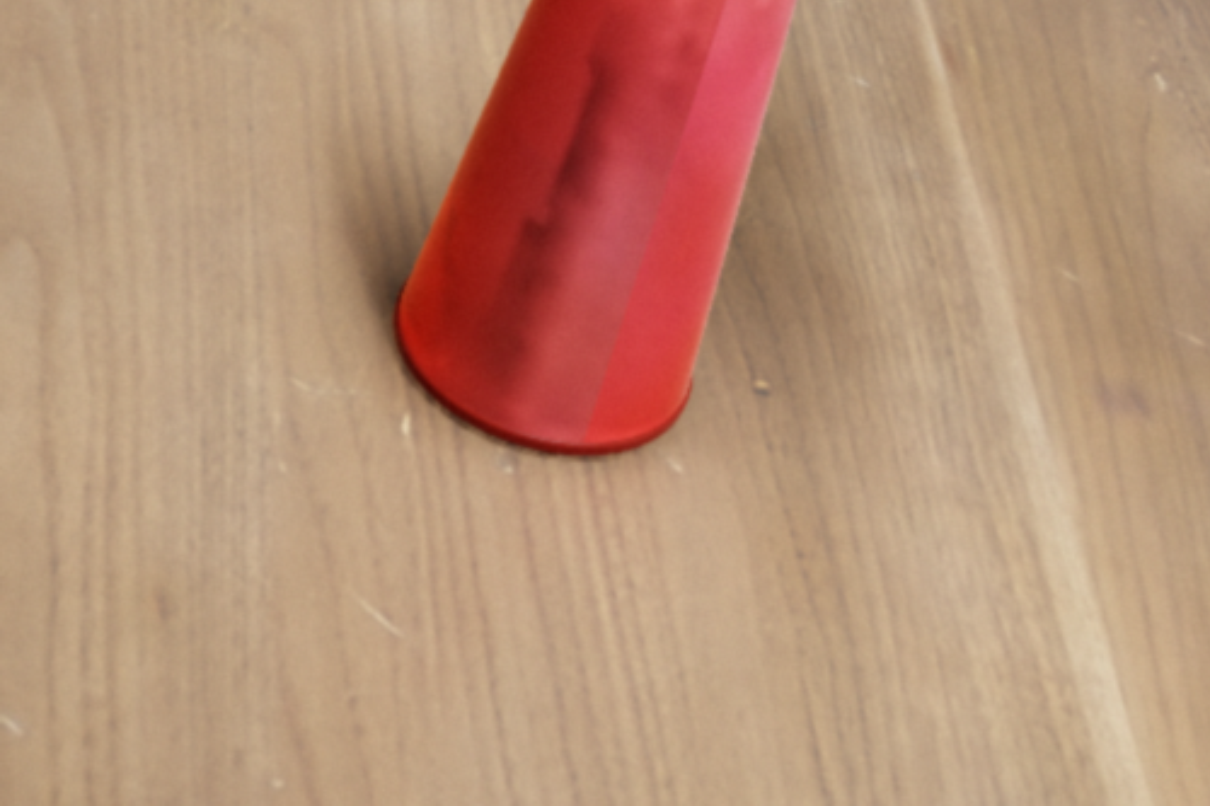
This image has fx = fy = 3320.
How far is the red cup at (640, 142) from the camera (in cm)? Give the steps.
Physical size ≈ 6.1 cm
Endpoints: (486, 101), (747, 172)
Apparent size = √((747 - 486)² + (172 - 101)²) = 270 px
Depth = focal length · physical size / apparent size = 3320 · 6.1 / 270 = 75.0 cm
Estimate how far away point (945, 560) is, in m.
0.79
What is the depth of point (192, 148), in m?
0.82
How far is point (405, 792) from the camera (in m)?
0.68
